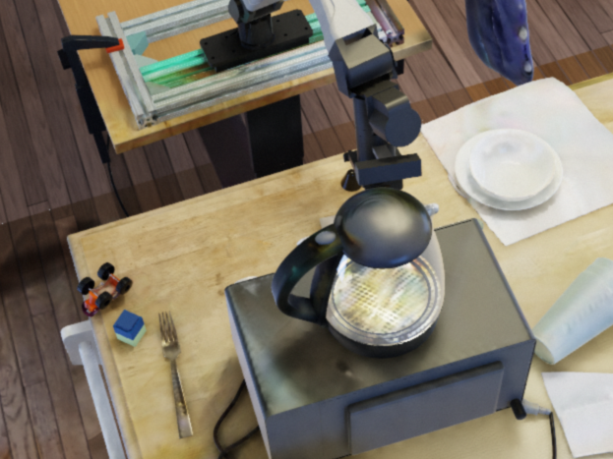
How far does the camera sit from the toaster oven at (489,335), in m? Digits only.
1.40

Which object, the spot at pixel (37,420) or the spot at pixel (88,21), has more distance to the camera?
spot at pixel (37,420)

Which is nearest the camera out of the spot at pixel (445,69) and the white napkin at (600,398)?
white napkin at (600,398)

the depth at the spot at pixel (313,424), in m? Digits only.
1.40

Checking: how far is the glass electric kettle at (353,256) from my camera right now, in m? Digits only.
1.25

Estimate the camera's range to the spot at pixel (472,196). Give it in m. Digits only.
1.76

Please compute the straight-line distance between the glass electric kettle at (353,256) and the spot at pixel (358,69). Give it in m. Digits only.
0.38

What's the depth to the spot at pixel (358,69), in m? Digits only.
1.54

